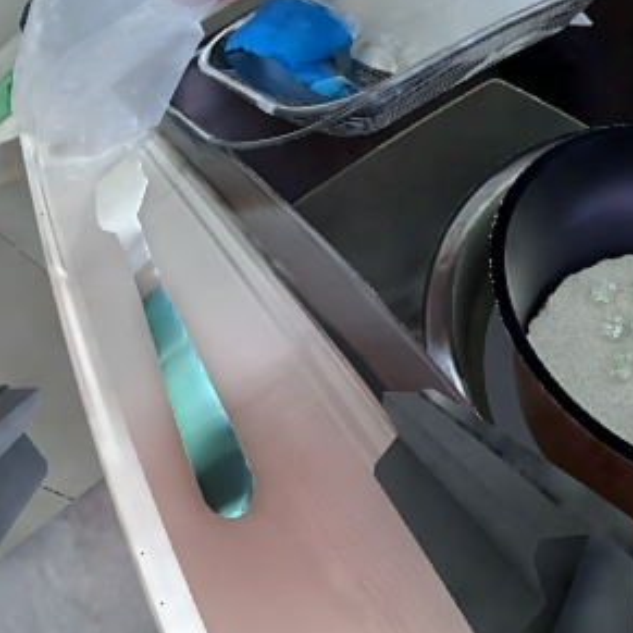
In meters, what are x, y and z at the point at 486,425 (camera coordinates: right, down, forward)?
(0.030, 0.018, 0.089)

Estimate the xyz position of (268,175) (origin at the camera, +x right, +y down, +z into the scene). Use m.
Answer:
(-0.045, -0.146, 0.529)

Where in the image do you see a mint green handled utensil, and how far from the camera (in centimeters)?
[201, 440], 17.7 centimeters

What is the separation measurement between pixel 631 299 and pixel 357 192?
295 millimetres

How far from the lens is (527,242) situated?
325mm

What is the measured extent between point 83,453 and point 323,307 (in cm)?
114.2

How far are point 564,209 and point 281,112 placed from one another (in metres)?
0.195

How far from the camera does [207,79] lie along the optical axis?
0.439 m

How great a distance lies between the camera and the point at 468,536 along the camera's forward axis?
73 mm

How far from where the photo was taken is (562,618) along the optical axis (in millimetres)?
53

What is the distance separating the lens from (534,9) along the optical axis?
28.0cm

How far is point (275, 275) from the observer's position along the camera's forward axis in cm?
21.4

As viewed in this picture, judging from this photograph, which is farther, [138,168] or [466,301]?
[466,301]

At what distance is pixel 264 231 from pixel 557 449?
19.9 centimetres

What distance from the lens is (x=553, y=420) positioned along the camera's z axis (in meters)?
0.258

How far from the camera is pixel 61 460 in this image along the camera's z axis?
1.116 meters

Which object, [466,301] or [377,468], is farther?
[466,301]

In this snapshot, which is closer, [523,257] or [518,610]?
[518,610]

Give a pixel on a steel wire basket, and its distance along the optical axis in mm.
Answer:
[349, 120], 298 mm
